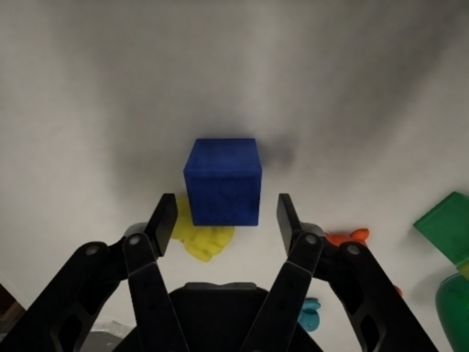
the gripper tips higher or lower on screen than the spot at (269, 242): higher
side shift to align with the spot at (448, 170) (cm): right: 22
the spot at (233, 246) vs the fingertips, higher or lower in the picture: lower
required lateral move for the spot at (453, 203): right
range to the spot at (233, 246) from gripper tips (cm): 13
